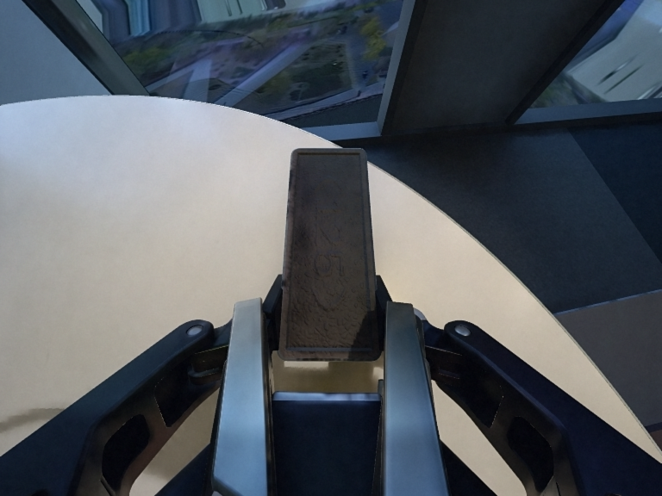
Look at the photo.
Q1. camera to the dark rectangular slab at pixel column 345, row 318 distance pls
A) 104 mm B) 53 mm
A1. A) 104 mm

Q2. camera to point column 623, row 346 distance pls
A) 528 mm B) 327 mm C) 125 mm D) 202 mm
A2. B) 327 mm

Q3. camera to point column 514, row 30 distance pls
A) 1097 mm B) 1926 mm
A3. A) 1097 mm

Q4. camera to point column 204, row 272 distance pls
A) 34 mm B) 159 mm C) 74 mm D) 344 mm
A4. B) 159 mm

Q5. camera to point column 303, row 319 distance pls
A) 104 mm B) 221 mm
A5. A) 104 mm

